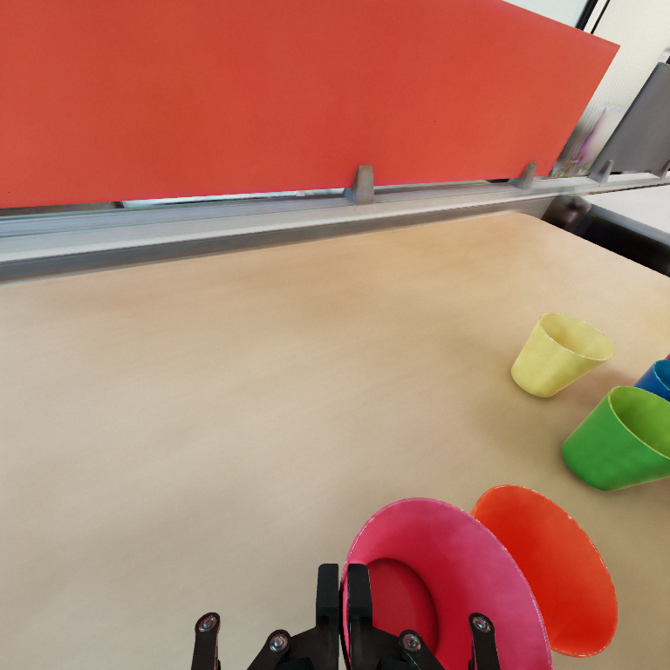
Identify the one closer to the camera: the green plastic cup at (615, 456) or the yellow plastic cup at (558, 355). the green plastic cup
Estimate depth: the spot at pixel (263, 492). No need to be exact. approximately 24 cm
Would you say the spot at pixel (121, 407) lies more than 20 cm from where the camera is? yes
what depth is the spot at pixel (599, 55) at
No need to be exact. approximately 72 cm
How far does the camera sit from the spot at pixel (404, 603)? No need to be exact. approximately 17 cm
